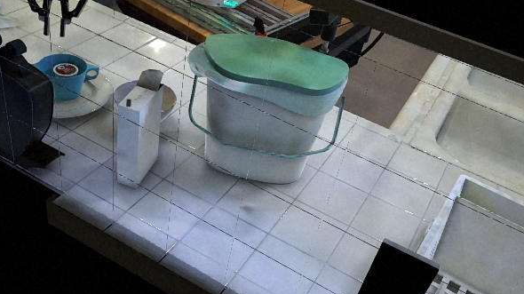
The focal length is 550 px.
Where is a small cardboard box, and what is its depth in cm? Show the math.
Position in the image: (133, 163)
Edge pixels: (133, 187), (143, 71)
Apparent size = √((143 - 133)² + (187 - 71)²) = 116 px
Actual size ≈ 20.7 cm
Distance from the camera = focal length × actual size / apparent size = 550 × 20.7 / 116 = 98.1 cm
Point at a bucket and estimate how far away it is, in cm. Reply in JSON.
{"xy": [309, 77], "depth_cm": 92.5}
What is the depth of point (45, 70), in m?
1.16
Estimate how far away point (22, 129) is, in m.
0.93
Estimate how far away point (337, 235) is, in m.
1.00
